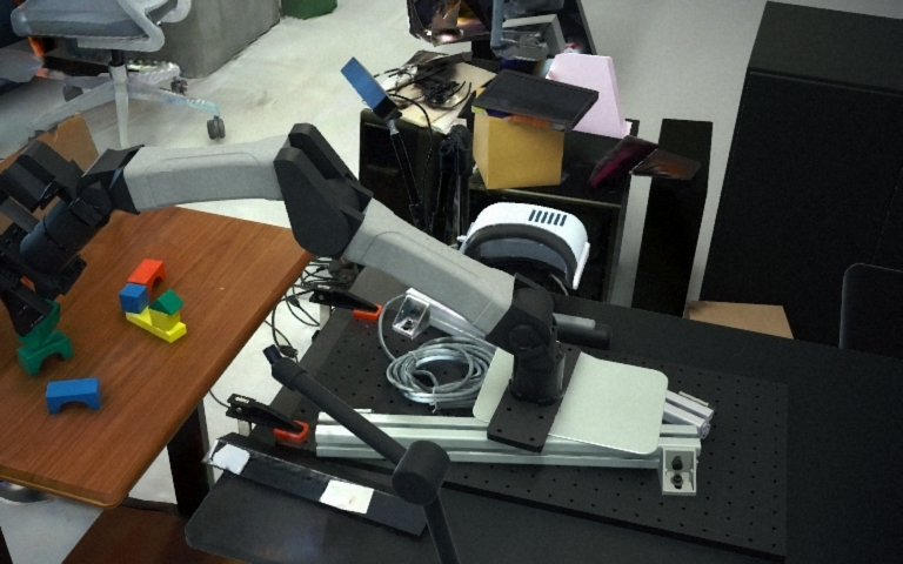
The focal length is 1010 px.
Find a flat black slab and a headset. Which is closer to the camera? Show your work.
Flat black slab: pixel (526, 92), depth ≈ 231.6 cm
Headset: pixel (501, 240), depth ≈ 145.6 cm
Compare the depths: 145.6 < 231.6
Answer: headset
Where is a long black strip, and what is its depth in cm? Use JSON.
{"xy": [256, 461], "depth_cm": 120.8}
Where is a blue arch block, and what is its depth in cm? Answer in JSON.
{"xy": [60, 388], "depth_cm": 124.1}
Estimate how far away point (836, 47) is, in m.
2.391
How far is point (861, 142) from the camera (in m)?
2.270
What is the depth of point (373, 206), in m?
1.143
